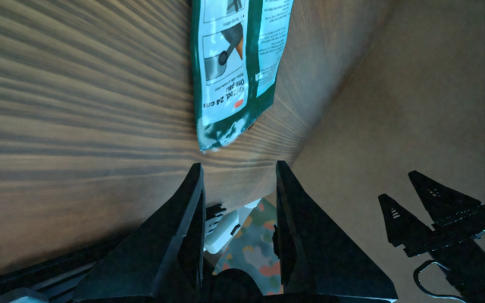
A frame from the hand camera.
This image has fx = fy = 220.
Input: How far past the fingertips, in the pointing direction, is the green white package located at (220,43)? (Unit: inches) Round it.
Output: 4 inches
Input: How far do I shift left or right to line up with pixel (352,20)? (Unit: inches) Round it.
Output: 8 inches to the right
Input: Align with the green white package located at (220,43): left or right?
Output: left
Input: In the left-right direction, how far is pixel (187,134) from the fingers? (Unit: inches) Round it.
Output: 2 inches to the left
Input: How far ahead of the fingertips is pixel (352,20), measured along the gripper's pointing direction? (Unit: inches) Round it.
Output: 15 inches
